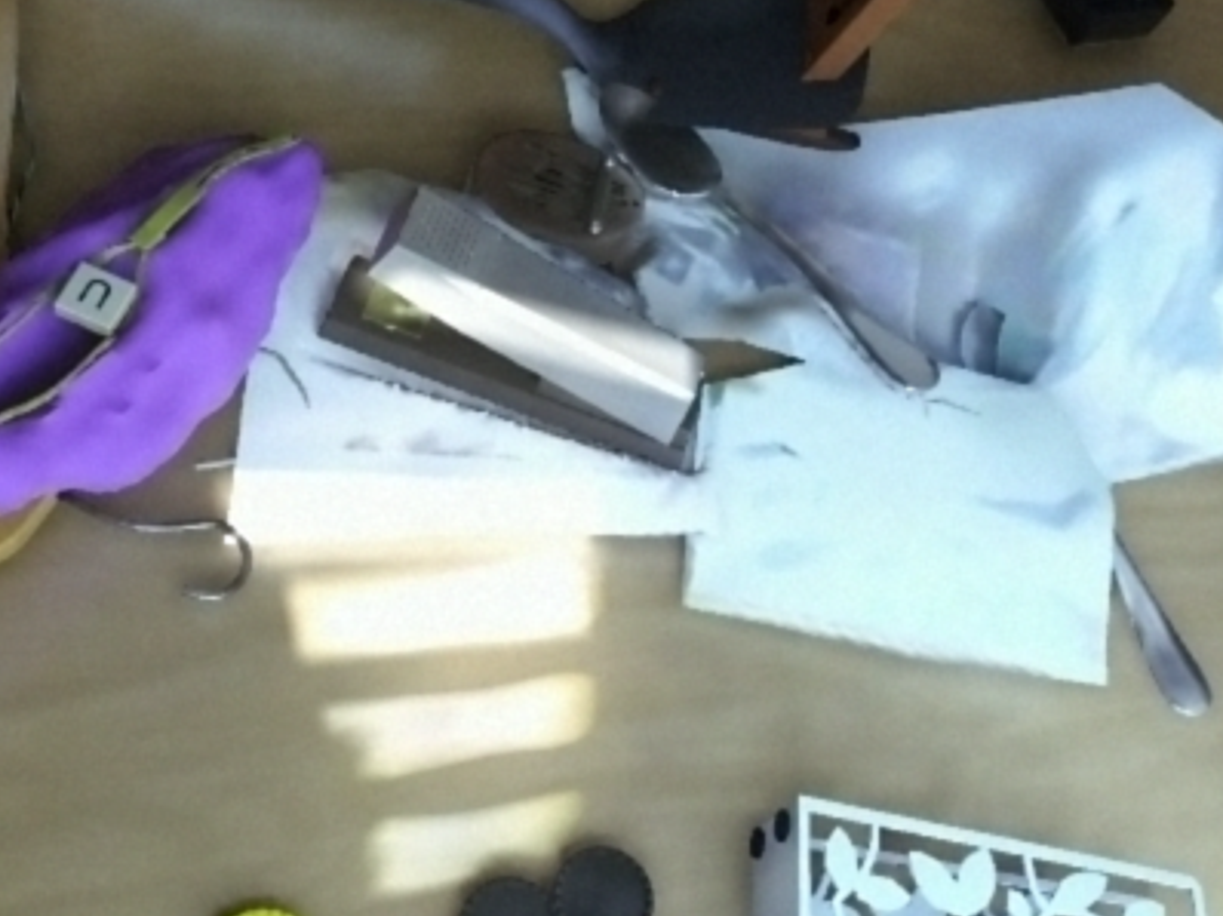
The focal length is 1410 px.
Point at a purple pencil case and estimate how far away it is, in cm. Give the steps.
Position in the image: (56, 419)
Edge pixels: (11, 261), (183, 440)
Size in the image = √((183 − 11)² + (440 − 261)²) = 248 px
Real size ≈ 7.8 cm
Depth = focal length × real size ÷ size in the image = 1410 × 7.8 ÷ 248 = 44.3 cm
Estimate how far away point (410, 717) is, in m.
0.464
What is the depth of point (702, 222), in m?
0.582
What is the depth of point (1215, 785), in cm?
53.3
